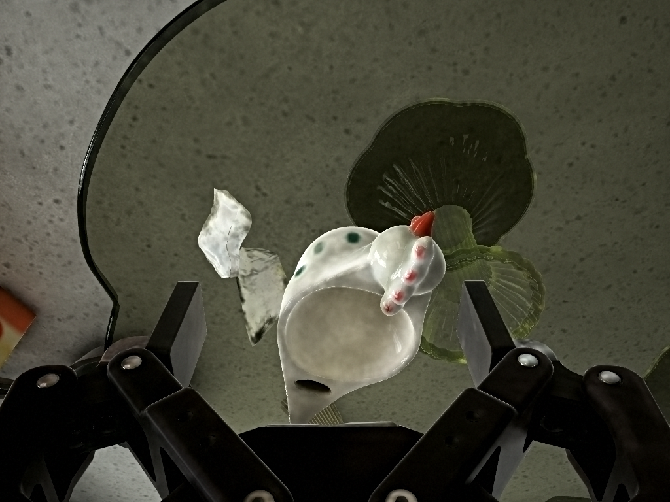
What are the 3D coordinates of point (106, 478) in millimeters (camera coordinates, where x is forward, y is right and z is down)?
(468, -196, 195)

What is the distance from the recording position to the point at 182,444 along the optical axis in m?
0.110

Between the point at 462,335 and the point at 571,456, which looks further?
the point at 462,335

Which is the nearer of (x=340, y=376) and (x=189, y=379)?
(x=189, y=379)

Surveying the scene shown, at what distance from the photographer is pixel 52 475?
0.135 metres

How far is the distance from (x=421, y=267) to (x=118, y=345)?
86 mm

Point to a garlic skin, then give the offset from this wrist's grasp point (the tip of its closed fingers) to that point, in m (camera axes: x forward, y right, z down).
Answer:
(260, 270), offset (0.008, -0.026, -0.005)

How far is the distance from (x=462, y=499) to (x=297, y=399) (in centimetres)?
9.3

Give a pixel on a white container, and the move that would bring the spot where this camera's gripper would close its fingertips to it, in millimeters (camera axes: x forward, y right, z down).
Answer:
(359, 278), offset (-30, 10, -4)

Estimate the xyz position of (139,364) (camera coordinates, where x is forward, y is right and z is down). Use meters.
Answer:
(0.136, -0.049, 0.028)

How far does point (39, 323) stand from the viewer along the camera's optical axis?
370 mm

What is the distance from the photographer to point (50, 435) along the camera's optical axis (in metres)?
0.132

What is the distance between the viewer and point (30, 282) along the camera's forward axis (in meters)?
0.351

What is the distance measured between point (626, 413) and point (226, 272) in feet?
0.427

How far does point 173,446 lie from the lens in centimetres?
11.0

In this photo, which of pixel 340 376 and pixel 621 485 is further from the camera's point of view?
pixel 340 376

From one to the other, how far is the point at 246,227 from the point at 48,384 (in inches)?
2.82

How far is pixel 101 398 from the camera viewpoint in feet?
0.439

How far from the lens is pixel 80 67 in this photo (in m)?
0.276
